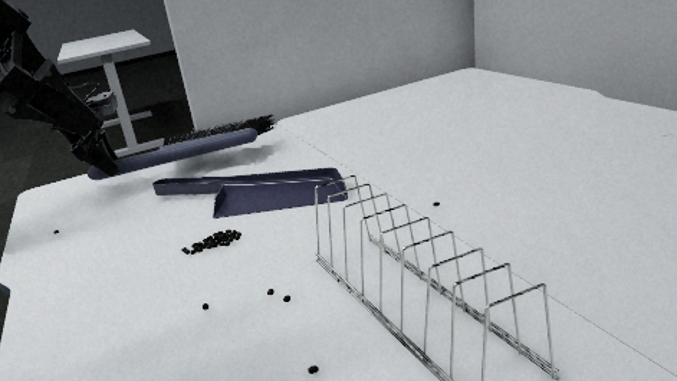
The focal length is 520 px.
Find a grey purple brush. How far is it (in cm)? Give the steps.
Position in the image: (181, 144)
Edge pixels: (115, 162), (272, 123)
Span in the image = sqrt((272 - 115)^2 + (162 - 123)^2) = 162 px
Physical span: about 33.0 cm
Distance from the camera = focal length * physical span / span in the image = 520 * 33.0 / 162 = 105.9 cm
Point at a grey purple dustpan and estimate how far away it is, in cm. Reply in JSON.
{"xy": [302, 191], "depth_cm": 88.8}
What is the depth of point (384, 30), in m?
1.345
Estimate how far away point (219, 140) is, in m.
1.038
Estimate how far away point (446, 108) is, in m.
1.177
